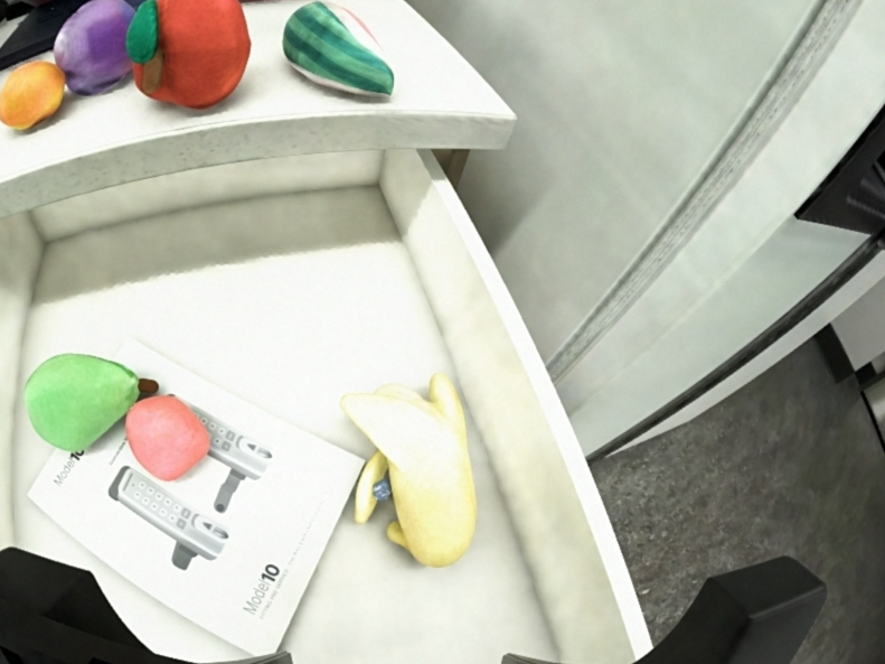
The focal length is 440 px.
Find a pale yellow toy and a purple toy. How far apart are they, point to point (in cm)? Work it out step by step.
Pale yellow toy: at (389, 421), depth ≈ 25.8 cm
Purple toy: at (103, 44), depth ≈ 17.9 cm
Difference in the image plane ≈ 30.1 cm
Depth difference = 25.8 - 17.9 = 7.9 cm
Total distance = √(difference in the image plane² + depth difference²) = √(30.1² + 7.9²) = 31.1 cm
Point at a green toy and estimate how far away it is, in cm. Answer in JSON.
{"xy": [72, 403], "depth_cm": 22.1}
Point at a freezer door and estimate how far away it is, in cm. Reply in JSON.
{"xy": [788, 236], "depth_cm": 19.5}
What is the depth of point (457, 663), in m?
0.244
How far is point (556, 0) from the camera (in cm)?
27.1
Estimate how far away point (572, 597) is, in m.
0.234
